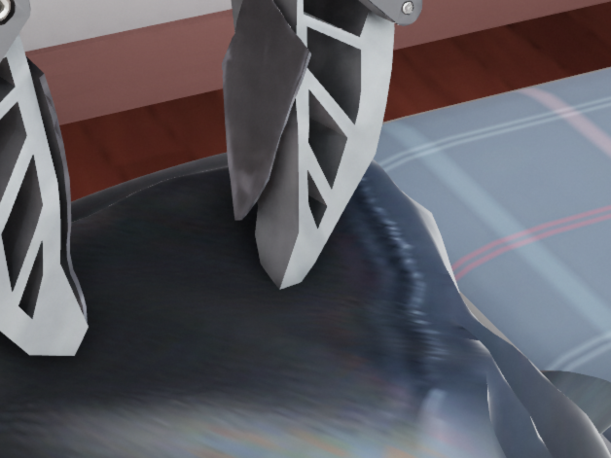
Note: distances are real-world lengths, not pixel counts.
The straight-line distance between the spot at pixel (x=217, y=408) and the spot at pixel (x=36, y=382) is 3.4 cm.
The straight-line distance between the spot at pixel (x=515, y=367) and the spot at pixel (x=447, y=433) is 4.4 cm.
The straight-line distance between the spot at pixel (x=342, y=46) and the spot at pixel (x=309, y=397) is 6.8 cm.
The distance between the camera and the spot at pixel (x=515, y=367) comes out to 37.8 cm.
